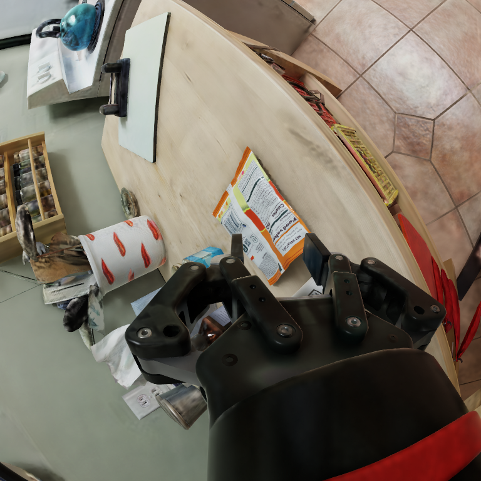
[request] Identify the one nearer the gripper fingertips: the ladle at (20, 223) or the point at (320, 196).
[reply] point at (320, 196)
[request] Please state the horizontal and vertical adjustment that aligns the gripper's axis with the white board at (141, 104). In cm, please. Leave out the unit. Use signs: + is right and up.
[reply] (-20.9, 15.9)
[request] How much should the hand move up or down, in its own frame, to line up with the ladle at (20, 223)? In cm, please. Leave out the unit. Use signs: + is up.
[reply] -1.9
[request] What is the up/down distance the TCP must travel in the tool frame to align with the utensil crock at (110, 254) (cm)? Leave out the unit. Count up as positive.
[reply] -13.0
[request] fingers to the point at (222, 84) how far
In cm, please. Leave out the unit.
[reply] 22.8
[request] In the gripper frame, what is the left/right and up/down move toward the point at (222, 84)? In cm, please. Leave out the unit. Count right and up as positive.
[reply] (-4.1, 15.0)
